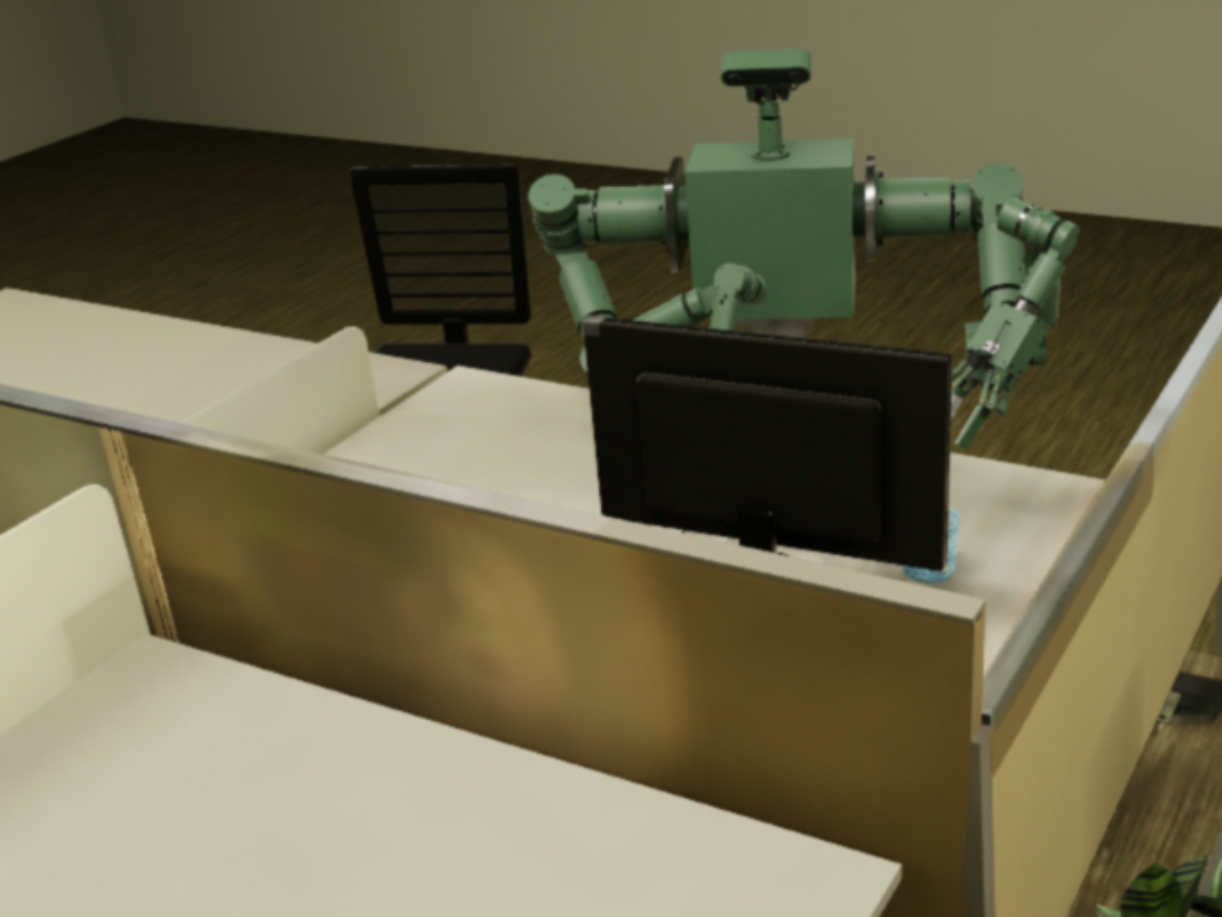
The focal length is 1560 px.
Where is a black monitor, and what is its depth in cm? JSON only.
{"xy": [718, 417], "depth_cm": 229.3}
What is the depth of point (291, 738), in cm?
235.6
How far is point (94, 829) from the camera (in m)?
2.200
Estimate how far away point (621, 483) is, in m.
2.456
